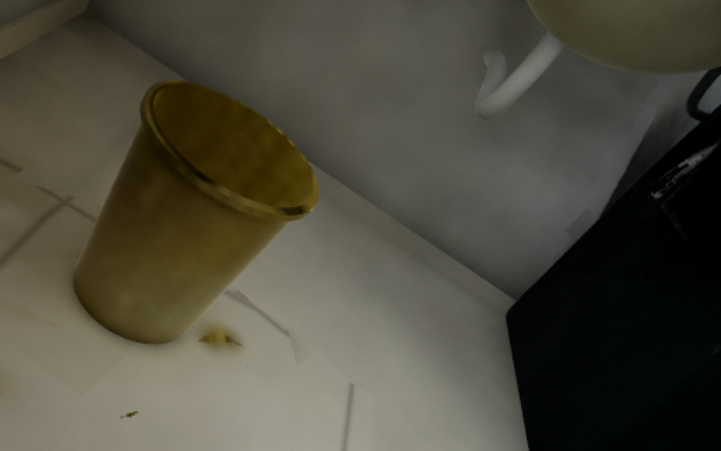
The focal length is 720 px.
> How long is the yellow bucket @ (x=168, y=185) physically?
35.2 cm
> Before I do anything, I need to know how wide the yellow bucket @ (x=168, y=185) is.
20.4 cm
> depth of the yellow bucket @ (x=168, y=185)
83.0 cm
